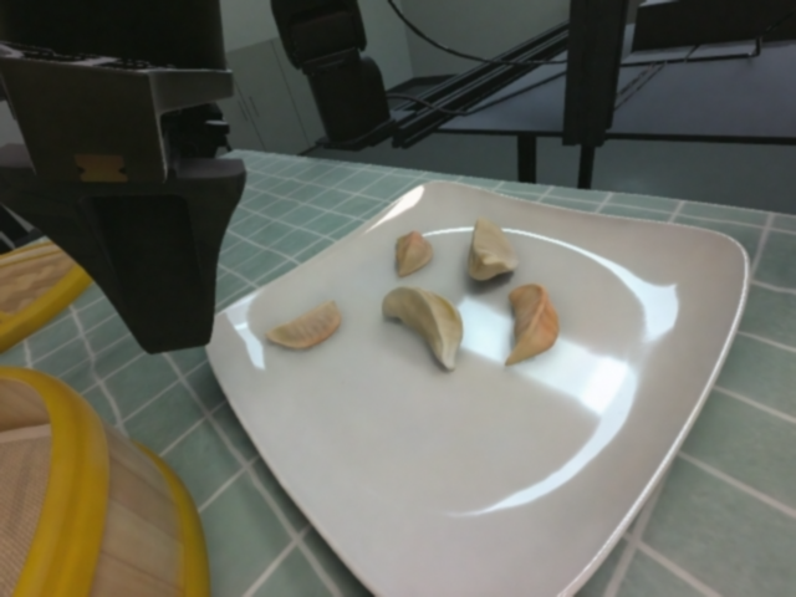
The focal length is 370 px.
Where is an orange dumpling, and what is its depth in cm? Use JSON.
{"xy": [529, 331], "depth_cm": 17.3}
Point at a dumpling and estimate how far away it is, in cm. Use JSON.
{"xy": [485, 263], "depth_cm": 20.3}
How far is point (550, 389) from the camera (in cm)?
16.8
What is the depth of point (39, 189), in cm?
8.3
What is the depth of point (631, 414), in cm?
15.0
